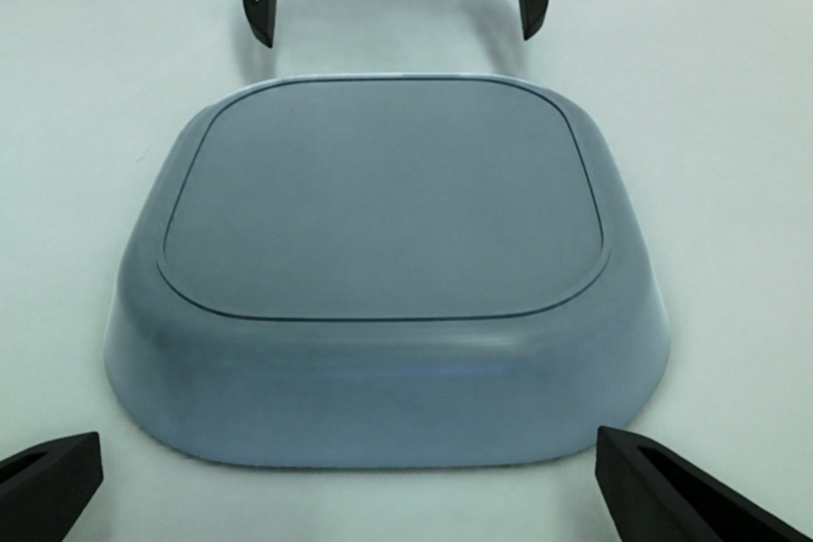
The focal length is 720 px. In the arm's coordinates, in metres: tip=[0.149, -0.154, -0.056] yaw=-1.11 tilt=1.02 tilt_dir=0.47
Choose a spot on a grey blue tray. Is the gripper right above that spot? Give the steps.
Grey blue tray: at (368, 334)
Going straight down, the gripper lands at: (355, 520)
Offset right in the image ≈ 0.003 m
Offset up in the image ≈ 0.024 m
Image right, in the arm's axes = (cos(yaw), sin(yaw)) = (cos(-1.11), sin(-1.11)) = (0.445, -0.896)
Image up, in the arm's axes = (-sin(yaw), cos(yaw)) = (0.896, 0.445)
Move = offset right * image right + offset up * image up = 0.003 * (0.445, -0.896) + 0.024 * (0.896, 0.445) = (0.023, 0.008) m
Goal = tip + move = (0.149, -0.154) + (0.023, 0.008) = (0.172, -0.146) m
Length of the move = sqrt(0.023^2 + 0.008^2) = 0.024 m
Lined up (within 0.02 m)? 0.024 >= 0.02, so no
